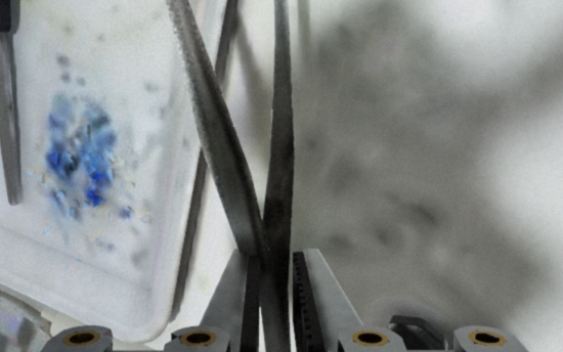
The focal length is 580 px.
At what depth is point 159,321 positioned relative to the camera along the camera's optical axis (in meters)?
0.254

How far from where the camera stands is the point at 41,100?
0.897ft

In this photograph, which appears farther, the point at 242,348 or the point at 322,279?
the point at 322,279

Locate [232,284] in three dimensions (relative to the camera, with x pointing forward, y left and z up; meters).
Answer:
(0.137, 0.011, -0.026)

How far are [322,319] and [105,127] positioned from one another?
0.178m

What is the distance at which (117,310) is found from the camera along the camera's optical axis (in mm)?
268

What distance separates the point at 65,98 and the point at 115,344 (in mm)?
118

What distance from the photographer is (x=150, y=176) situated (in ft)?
0.854

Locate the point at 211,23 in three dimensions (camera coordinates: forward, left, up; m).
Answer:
(0.215, 0.026, 0.056)

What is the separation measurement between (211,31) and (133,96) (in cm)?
5.8

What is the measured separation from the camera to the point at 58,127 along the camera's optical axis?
10.75 inches

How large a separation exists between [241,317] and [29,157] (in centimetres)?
20.5

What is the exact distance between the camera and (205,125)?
0.509 ft

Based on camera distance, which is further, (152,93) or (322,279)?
(152,93)

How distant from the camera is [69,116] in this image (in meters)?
0.270

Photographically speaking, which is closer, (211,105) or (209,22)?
(211,105)

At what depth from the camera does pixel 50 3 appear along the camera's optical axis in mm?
260
